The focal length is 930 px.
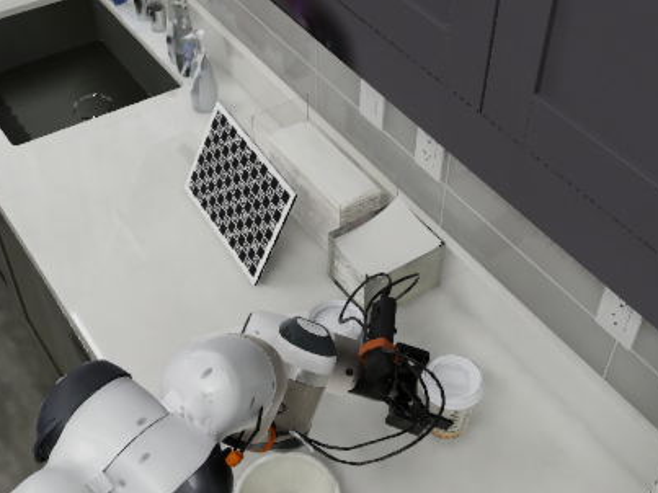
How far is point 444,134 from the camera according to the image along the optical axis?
986 millimetres

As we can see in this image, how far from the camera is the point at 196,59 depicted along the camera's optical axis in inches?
78.04

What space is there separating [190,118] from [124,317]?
57.4 cm

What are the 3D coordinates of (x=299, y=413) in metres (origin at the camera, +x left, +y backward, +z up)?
(0.040, -1.271, -0.229)

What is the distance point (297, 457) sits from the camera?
1.393 m

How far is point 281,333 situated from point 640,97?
2.198ft

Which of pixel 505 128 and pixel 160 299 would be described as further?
pixel 160 299

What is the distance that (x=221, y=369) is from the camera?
95.6 centimetres

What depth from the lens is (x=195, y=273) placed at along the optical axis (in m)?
1.723

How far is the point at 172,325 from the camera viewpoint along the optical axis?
5.364 feet

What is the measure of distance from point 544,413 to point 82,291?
33.10 inches

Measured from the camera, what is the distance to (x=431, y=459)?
1449 millimetres

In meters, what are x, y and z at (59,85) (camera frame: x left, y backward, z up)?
(0.694, -2.413, 0.415)

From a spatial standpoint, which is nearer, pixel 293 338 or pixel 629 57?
pixel 629 57

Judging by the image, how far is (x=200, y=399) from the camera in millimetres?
948

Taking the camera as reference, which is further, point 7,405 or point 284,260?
point 7,405

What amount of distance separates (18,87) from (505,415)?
1.565 metres
